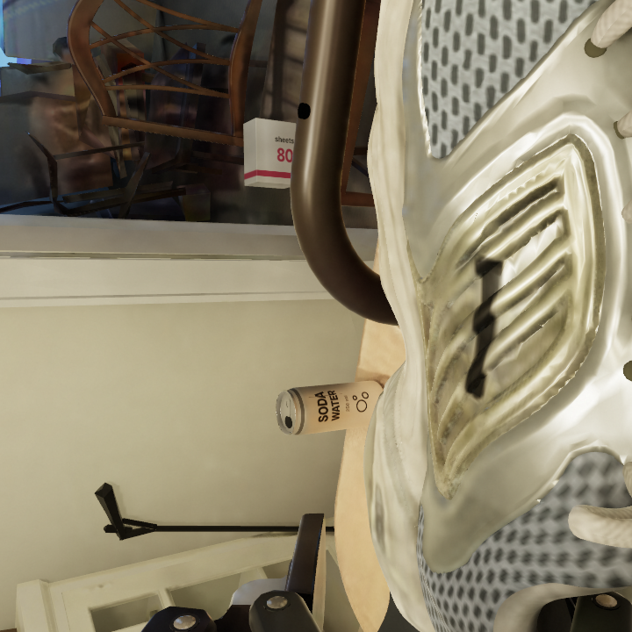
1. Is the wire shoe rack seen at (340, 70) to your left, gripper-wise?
yep
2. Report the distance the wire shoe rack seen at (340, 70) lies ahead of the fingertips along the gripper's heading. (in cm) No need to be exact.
Still 3 cm.
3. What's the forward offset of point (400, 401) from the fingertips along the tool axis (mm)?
It's 7 mm.
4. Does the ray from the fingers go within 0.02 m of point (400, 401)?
nope
